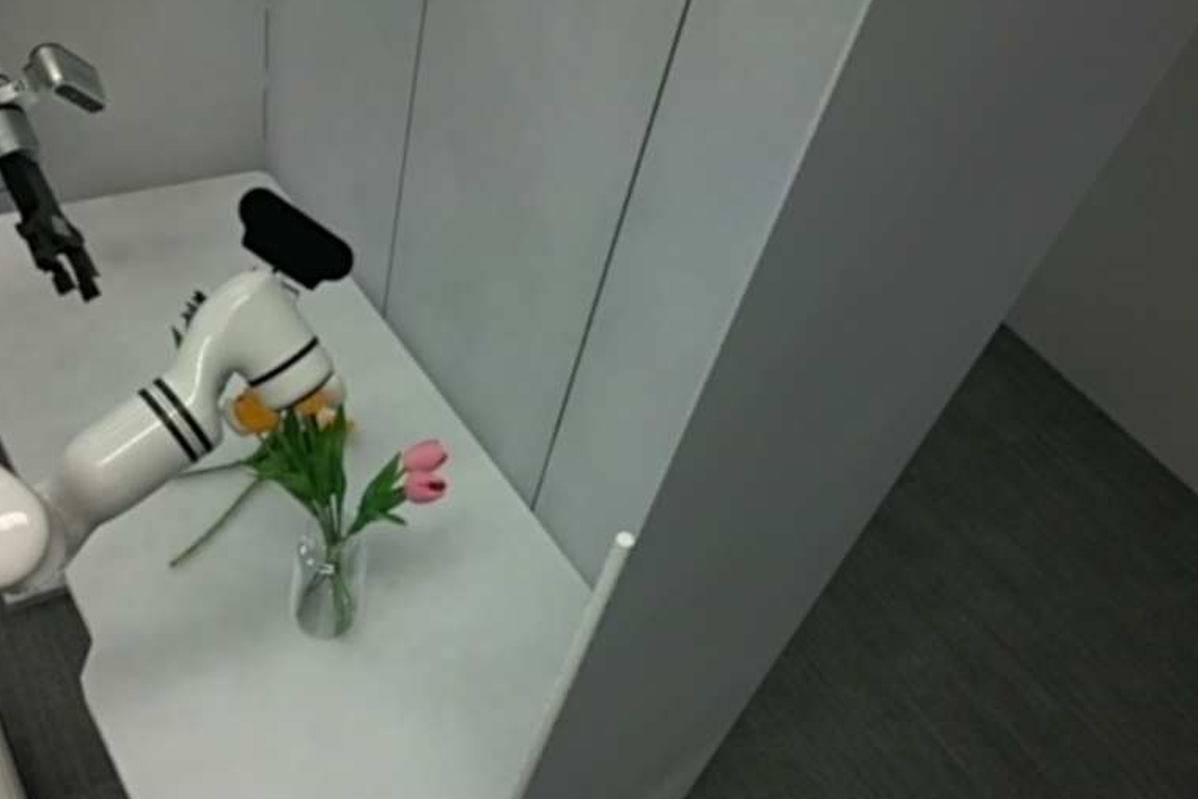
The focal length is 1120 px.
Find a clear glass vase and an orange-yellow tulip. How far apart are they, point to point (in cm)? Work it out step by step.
Clear glass vase: at (318, 570), depth ≈ 121.5 cm
Orange-yellow tulip: at (247, 416), depth ≈ 111.9 cm
Difference in the image plane ≈ 16.4 cm
Depth difference = 121.5 − 111.9 = 9.6 cm
Distance = √(difference in the image plane² + depth difference²) = √(16.4² + 9.6²) = 19.0 cm
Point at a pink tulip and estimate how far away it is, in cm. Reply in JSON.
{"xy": [429, 450], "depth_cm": 112.4}
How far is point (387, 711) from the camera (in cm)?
127.2
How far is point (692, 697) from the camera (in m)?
1.03
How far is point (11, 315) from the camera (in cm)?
156.2
